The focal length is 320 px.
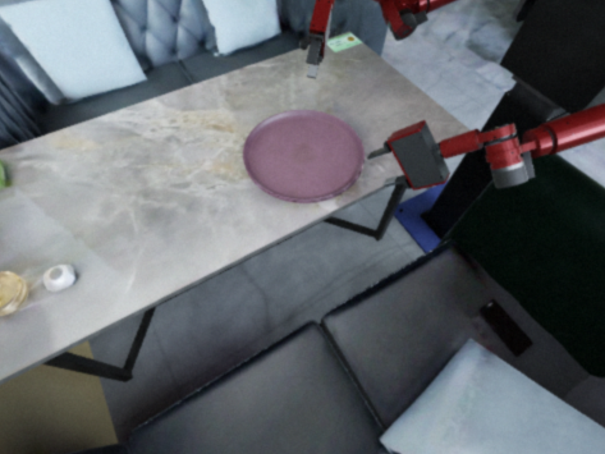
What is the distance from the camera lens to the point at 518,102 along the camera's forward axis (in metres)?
1.056

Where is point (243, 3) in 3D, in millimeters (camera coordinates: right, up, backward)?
(-291, 1104, -1580)

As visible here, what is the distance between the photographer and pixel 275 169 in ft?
3.010

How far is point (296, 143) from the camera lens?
970 millimetres

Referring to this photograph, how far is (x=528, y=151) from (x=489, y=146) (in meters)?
0.078

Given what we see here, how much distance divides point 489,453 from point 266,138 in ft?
3.118

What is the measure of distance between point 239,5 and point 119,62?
25.08 inches

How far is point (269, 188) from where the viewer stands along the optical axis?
0.880m

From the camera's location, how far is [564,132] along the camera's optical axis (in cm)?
62.0

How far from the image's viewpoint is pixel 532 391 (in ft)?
2.576

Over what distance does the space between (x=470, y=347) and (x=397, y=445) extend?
34.3 centimetres

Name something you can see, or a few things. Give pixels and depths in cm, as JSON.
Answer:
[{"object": "light blue cushion", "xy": [95, 49], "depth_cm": 137.9}, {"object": "purple round dish", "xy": [289, 148], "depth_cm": 95.9}, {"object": "black phone", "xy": [513, 340], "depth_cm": 99.1}]

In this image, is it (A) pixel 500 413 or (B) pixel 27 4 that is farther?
(B) pixel 27 4

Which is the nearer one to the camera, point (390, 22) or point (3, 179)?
point (3, 179)

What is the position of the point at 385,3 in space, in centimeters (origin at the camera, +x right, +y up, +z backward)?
(27.0, 72.9, -105.6)

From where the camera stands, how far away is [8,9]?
1220mm

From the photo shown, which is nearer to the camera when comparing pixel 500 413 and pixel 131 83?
pixel 500 413

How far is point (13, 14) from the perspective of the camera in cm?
122.7
